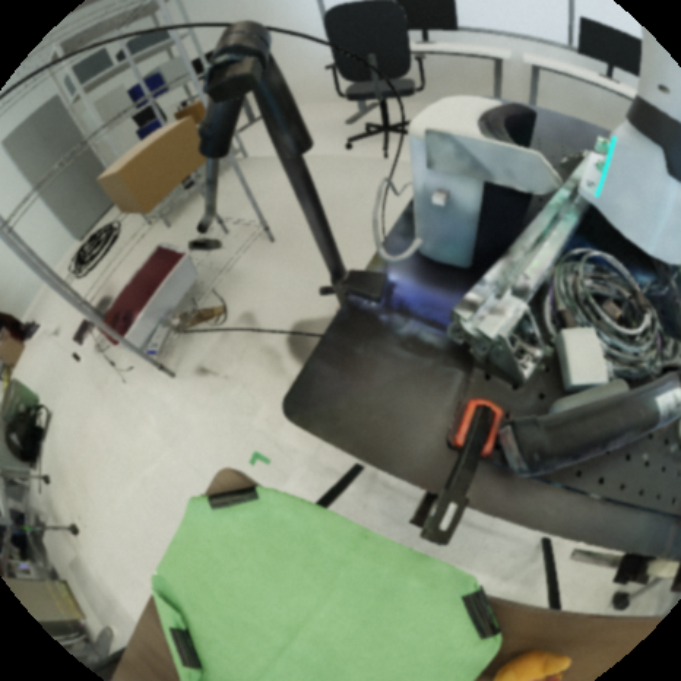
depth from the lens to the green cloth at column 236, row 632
15.4 cm

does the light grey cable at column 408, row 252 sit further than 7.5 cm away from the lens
yep

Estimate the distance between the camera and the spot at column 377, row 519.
77.3 cm

